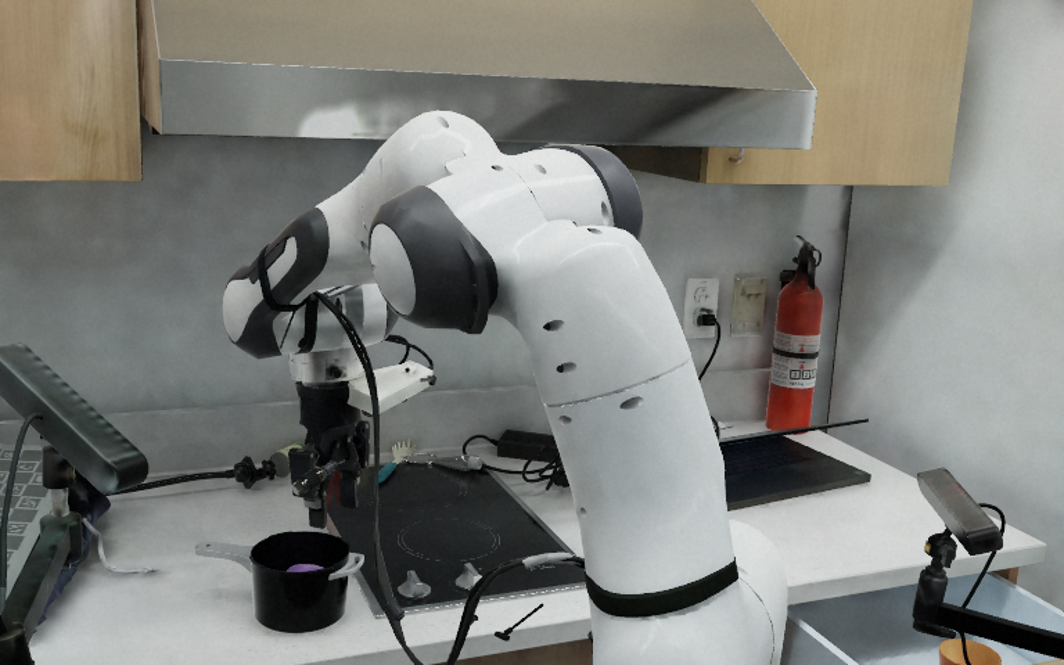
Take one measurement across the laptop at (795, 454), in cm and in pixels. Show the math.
True size: about 11.1 cm
Edges: (791, 428), (802, 495)
Apparent size = sqrt((802 - 791)^2 + (495 - 428)^2) = 68 px
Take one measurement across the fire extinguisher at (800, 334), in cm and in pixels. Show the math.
True size: about 8.2 cm
Edges: (774, 332), (819, 336)
Apparent size = sqrt((819 - 774)^2 + (336 - 332)^2) = 45 px
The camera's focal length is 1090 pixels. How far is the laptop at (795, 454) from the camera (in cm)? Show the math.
Distance from the camera = focal length * true size / apparent size = 1090 * 11.1 / 68 = 177.9 cm
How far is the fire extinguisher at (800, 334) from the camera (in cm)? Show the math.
Distance from the camera = focal length * true size / apparent size = 1090 * 8.2 / 45 = 198.6 cm
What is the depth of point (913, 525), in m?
1.65
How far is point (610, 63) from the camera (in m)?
1.24
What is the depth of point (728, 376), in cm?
207.1
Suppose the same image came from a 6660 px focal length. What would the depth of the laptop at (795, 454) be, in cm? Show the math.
Distance from the camera = focal length * true size / apparent size = 6660 * 11.1 / 68 = 1087.1 cm
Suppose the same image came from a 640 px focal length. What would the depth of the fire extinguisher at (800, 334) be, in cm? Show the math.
Distance from the camera = focal length * true size / apparent size = 640 * 8.2 / 45 = 116.6 cm
